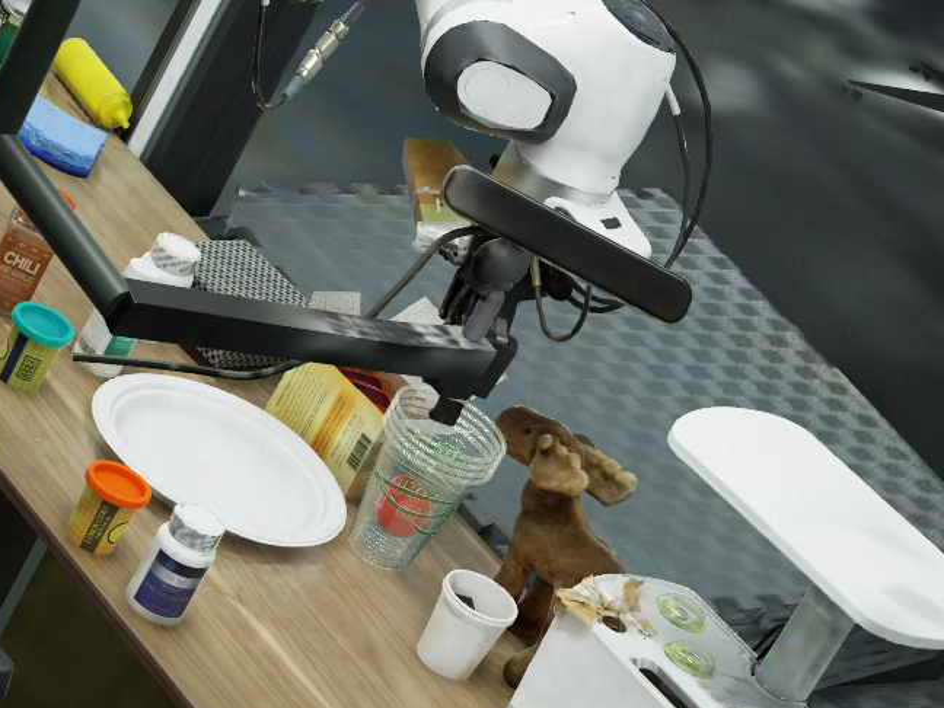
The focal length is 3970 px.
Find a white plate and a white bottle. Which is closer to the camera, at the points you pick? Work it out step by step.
White plate: pixel (195, 434), depth ~ 316.2 cm
White bottle: pixel (178, 573), depth ~ 287.1 cm
Comparison: 287.1 < 316.2
Answer: white bottle
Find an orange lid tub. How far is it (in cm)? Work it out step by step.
Pixel: (91, 523)
Edge pixels: (74, 510), (120, 536)
Span in pixels = sqrt((120 - 74)**2 + (536 - 510)**2) = 53 px
Physical span ~ 3.9 cm
Depth = focal length * physical span / span in pixels = 3970 * 3.9 / 53 = 292.1 cm
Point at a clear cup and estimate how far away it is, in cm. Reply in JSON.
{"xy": [411, 512], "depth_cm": 308.6}
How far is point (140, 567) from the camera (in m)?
2.891
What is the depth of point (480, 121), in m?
2.864
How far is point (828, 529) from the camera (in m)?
2.805
